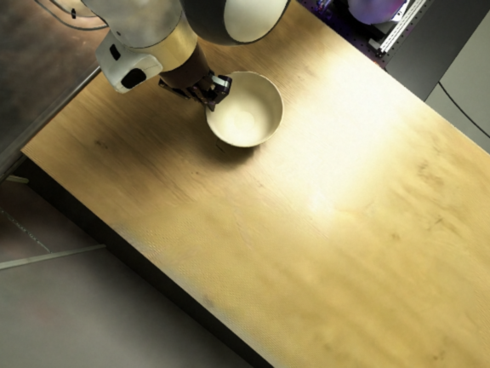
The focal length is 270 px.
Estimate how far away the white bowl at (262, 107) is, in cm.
53.3
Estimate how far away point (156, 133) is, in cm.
56.4
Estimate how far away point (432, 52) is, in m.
0.79
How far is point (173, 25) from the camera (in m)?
0.29
